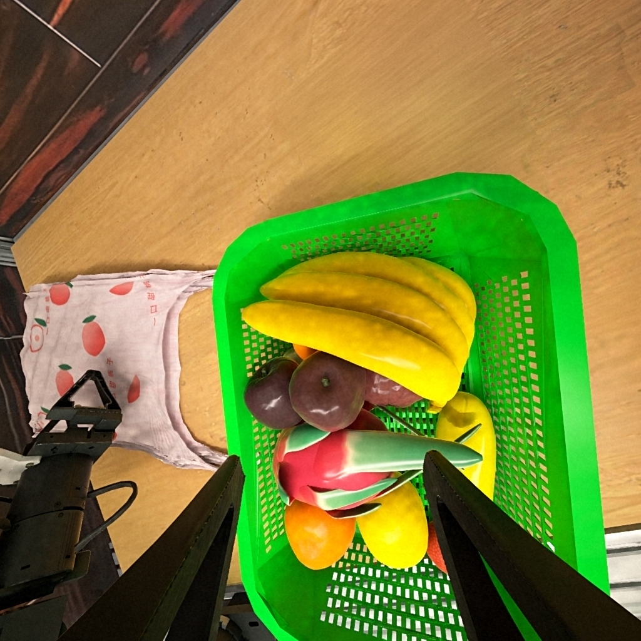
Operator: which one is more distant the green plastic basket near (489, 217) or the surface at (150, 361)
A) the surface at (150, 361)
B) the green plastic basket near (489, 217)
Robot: A
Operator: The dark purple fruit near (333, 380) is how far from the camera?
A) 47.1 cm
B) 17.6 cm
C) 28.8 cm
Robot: B
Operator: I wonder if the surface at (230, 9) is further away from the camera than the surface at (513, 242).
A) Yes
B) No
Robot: A
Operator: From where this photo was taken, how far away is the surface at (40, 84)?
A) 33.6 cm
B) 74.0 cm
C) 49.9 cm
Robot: A
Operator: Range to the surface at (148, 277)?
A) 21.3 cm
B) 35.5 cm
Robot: B
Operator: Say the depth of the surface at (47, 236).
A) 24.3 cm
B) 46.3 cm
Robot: B
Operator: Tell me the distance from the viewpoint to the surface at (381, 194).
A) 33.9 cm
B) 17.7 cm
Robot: B
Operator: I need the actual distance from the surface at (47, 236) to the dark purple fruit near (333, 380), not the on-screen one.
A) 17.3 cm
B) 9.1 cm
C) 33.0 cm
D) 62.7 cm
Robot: D
